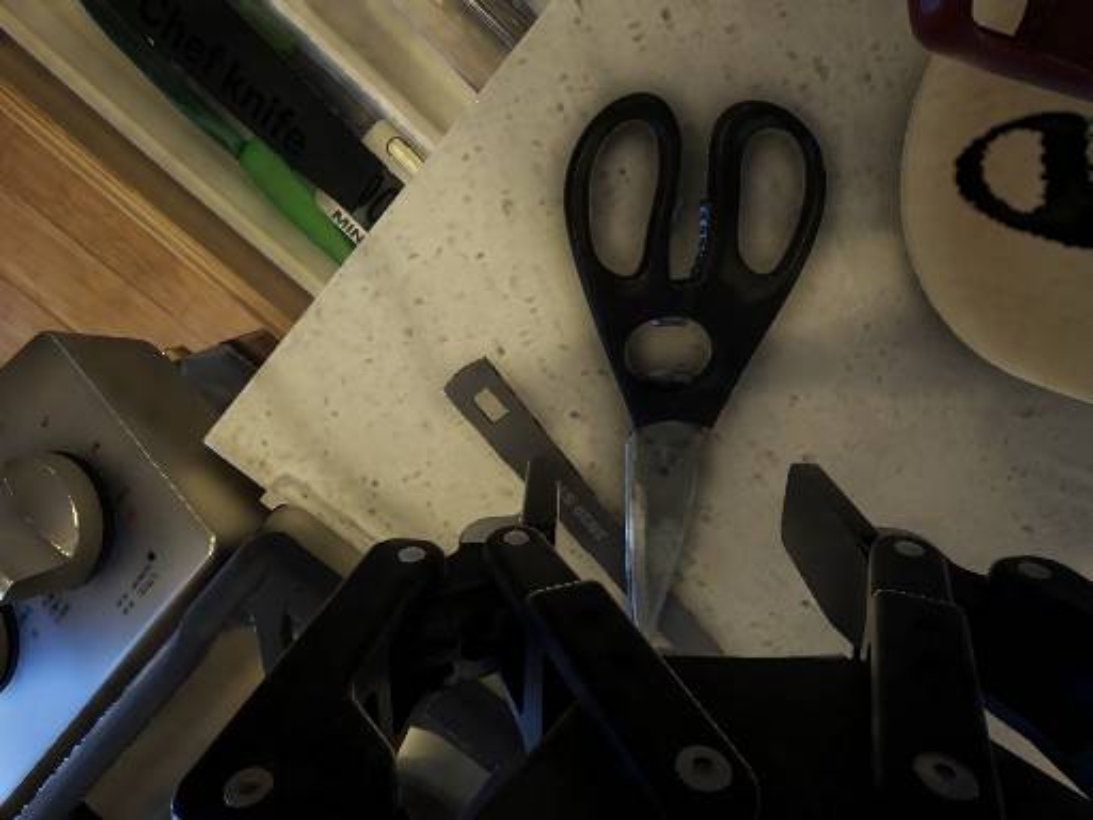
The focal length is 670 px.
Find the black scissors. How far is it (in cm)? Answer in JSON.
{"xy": [673, 468], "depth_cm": 24.6}
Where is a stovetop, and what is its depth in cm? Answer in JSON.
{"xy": [289, 571], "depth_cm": 22.6}
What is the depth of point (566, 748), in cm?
8.1
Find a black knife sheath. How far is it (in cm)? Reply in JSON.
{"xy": [287, 103], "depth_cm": 35.1}
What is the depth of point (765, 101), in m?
0.213
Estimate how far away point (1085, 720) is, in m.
0.110
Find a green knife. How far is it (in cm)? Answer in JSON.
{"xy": [139, 52], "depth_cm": 35.1}
